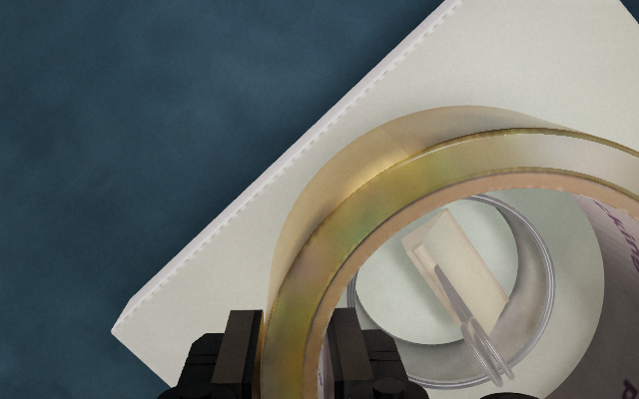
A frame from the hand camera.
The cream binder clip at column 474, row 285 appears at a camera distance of 19 centimeters.
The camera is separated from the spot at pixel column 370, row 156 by 15 centimeters.
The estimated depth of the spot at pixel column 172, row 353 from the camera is 20 centimeters.
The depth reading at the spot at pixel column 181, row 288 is 20 centimeters.
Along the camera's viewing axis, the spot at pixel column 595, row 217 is 18 centimeters out.
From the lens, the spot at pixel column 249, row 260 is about 20 centimeters away.
